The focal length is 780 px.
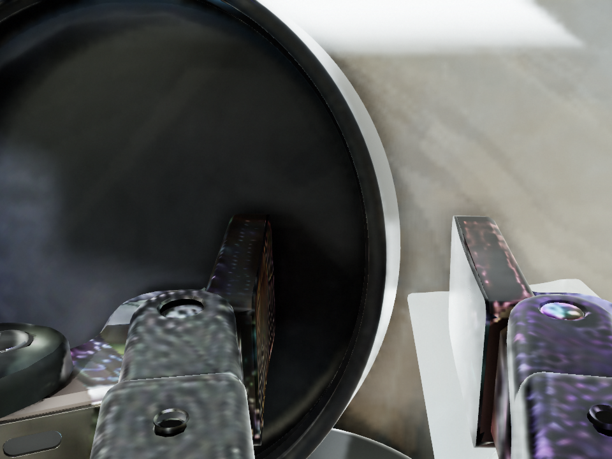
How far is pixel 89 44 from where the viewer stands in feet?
0.47

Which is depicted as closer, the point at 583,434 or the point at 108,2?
the point at 583,434

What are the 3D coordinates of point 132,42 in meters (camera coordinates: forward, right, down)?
(0.141, -0.031, -0.033)

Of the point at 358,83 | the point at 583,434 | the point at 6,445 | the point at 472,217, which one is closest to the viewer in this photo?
the point at 583,434

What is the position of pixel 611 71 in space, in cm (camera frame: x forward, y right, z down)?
(14.6, 5.8, -3.0)

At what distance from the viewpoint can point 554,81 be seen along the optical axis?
14.7 centimetres

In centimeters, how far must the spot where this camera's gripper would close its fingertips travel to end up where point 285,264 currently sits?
1.4

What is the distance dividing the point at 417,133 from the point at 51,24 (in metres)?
0.07

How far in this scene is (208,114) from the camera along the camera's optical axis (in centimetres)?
13.9

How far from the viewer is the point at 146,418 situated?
6.1cm

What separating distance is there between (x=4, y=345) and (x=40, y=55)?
3.01 inches

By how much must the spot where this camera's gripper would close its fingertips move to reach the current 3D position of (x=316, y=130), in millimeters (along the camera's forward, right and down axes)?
(0, -8, -24)

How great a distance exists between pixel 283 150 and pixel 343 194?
1.3cm

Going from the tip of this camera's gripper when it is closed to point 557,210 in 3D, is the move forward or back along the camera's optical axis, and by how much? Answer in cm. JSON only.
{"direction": "forward", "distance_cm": 1.9}

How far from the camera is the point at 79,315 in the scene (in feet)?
0.48

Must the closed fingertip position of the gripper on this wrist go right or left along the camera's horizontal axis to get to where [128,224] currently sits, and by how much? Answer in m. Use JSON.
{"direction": "left", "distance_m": 0.042}

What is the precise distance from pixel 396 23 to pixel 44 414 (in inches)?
3.74

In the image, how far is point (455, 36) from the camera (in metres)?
0.14

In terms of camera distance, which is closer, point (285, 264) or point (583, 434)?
point (583, 434)

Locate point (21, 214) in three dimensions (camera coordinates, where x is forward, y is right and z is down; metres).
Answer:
(0.147, -0.052, -0.003)

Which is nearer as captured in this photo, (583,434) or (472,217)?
(583,434)

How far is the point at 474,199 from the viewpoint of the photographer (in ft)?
0.51

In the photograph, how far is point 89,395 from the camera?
84 millimetres

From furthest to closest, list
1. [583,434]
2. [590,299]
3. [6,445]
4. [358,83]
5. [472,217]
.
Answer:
1. [358,83]
2. [472,217]
3. [590,299]
4. [6,445]
5. [583,434]

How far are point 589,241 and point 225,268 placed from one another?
0.09 meters

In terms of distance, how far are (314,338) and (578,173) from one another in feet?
0.20

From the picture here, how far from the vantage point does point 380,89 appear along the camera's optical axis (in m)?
0.15
